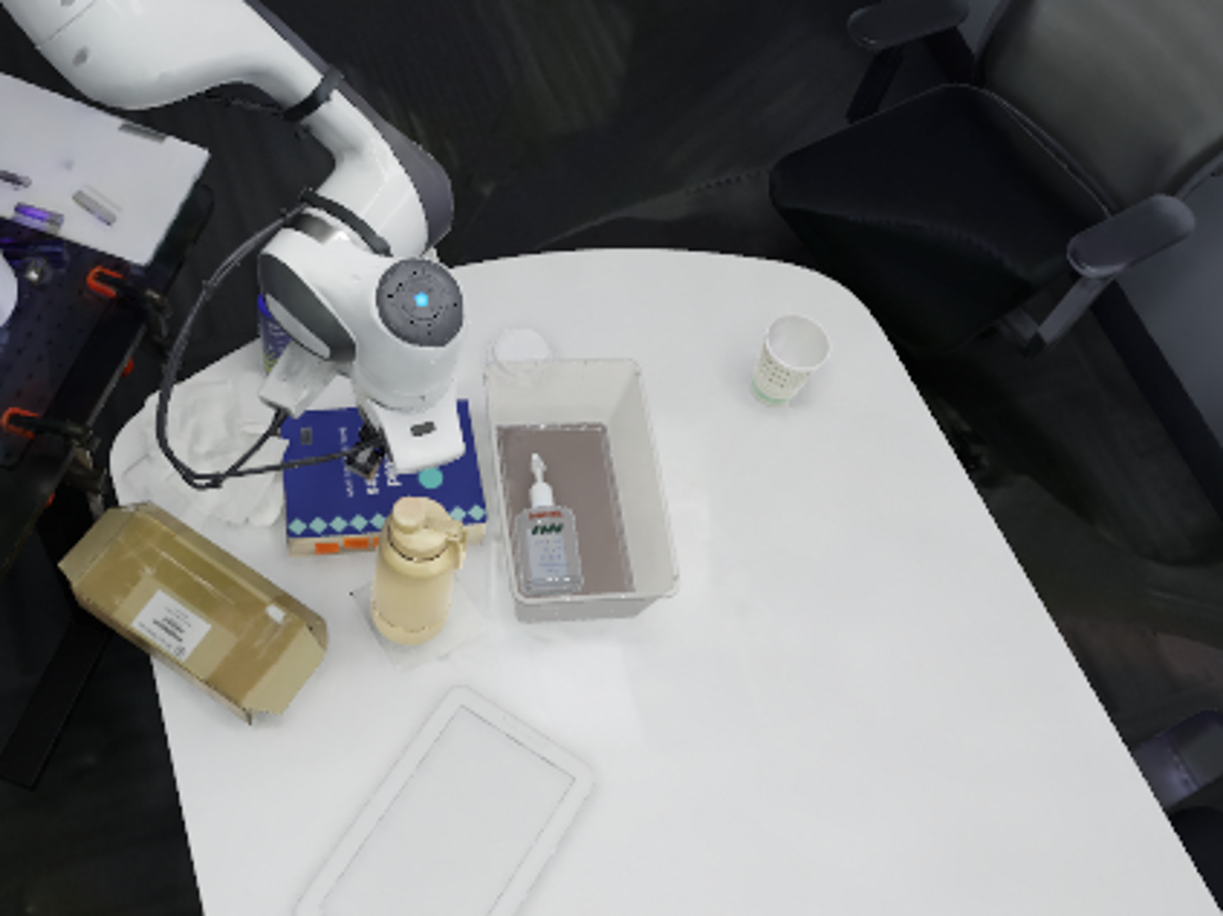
<question>Check the length of the brown cardboard package at (215,634). Report lengths in feet. No need to be exact.</question>
<answer>1 ft or so.</answer>
<question>What's the distance to the brown cardboard package at (215,634) from the camera position, in feet? No need to be exact.</question>
<answer>It's 5 ft away.</answer>
<question>Please tell me the depth of the sanitizer bottle at (547,536) as seen from the camera. Report lengths in feet. No need to be exact.</question>
<answer>About 5 ft from the camera.</answer>
<question>depth from camera for the paper cup at (793,362)
Report lengths in feet. No need to be exact.</question>
<answer>It's 6 ft away.</answer>
<question>For this photo, is the white board at (7,148) or the pale yellow drink bottle at (400,579) closer to the camera?</question>
<answer>Closer: the pale yellow drink bottle</answer>
<question>If I'm looking through this camera, how far away is the clear plastic container at (565,397), in feet? No need to be exact.</question>
<answer>Its depth is about 6 ft.</answer>
<question>Tell me if the brown cardboard package at (215,634) would slide into a 0.3 ft opening without touching the sides.</question>
<answer>no</answer>
